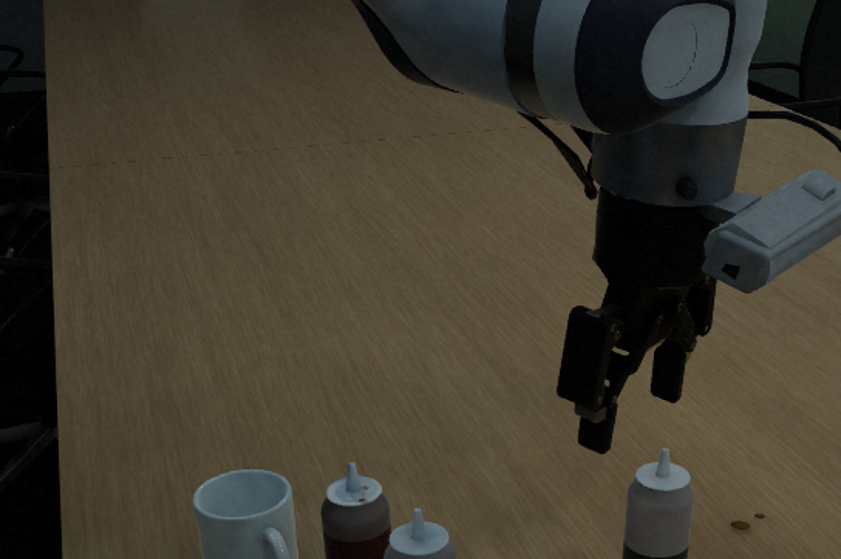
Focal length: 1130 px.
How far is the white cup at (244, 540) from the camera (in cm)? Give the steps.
Actual size ≈ 7.3 cm
Edges: (201, 545), (295, 535)
Size in the image = sqrt((295 - 201)^2 + (545 - 535)^2) = 95 px
Depth = focal length * actual size / size in the image = 1130 * 7.3 / 95 = 86.8 cm
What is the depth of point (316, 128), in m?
2.313
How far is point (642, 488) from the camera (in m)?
0.799
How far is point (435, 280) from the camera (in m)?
1.564
